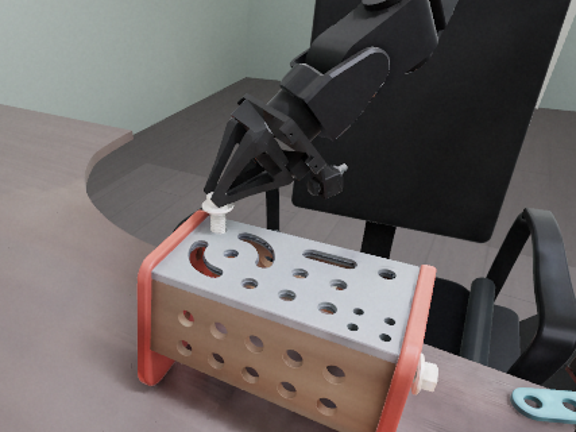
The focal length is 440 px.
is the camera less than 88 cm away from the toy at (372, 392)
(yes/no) Yes
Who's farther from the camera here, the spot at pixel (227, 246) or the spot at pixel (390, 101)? The spot at pixel (390, 101)
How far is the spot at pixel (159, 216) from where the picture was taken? 210.4 cm
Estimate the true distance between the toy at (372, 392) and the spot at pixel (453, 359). 23.0 cm
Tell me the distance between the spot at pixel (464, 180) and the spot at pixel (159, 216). 145.5 cm
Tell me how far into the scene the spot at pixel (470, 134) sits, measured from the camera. 102.8 cm
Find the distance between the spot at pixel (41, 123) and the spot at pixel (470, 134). 108.3 cm
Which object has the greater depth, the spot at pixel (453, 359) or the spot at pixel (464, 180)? The spot at pixel (464, 180)
